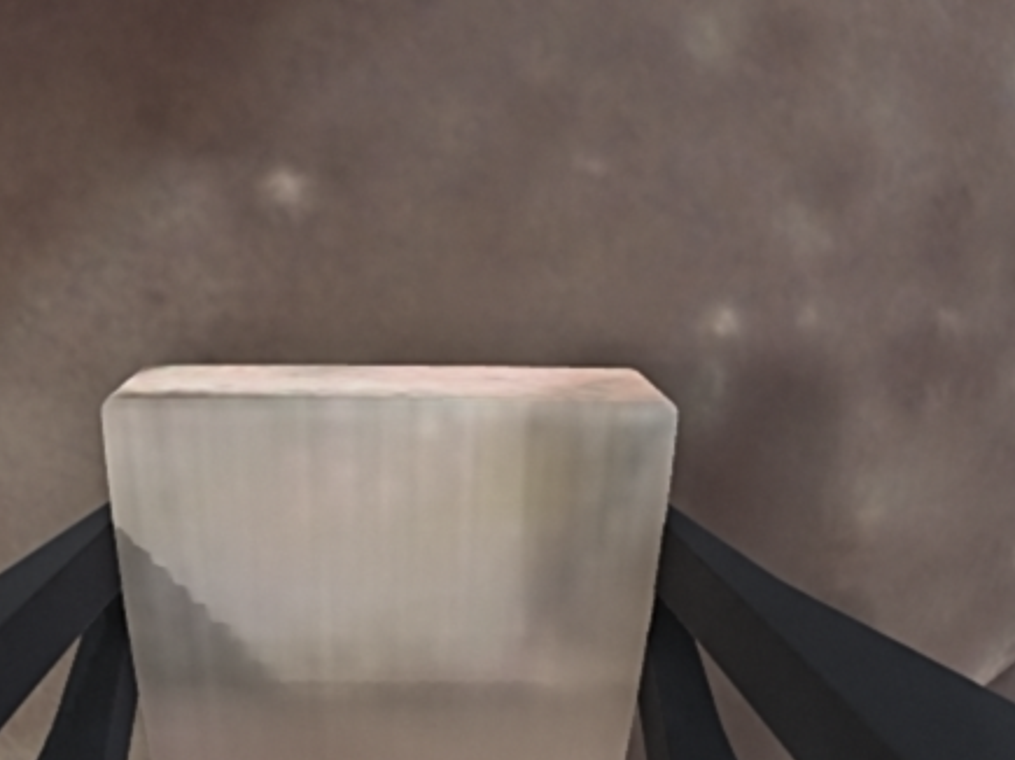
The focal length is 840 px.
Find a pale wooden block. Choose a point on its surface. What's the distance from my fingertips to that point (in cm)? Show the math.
Where the fingertips would meet: pixel (388, 528), depth ≈ 11.8 cm
Pale wooden block: pixel (353, 646), depth ≈ 10.6 cm
Ahead = object depth - fingertip depth = 10.6 - 11.8 = -1.2 cm
Right of the fingertips ≈ -0.4 cm
Down from the fingertips ≈ 1.4 cm
Straight-line distance = √(ahead² + right² + down²) = √((-1.2)² + (-0.4)² + 1.4²) = 1.9 cm
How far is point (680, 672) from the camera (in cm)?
10.2
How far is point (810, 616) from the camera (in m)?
0.073
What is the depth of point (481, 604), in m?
0.104
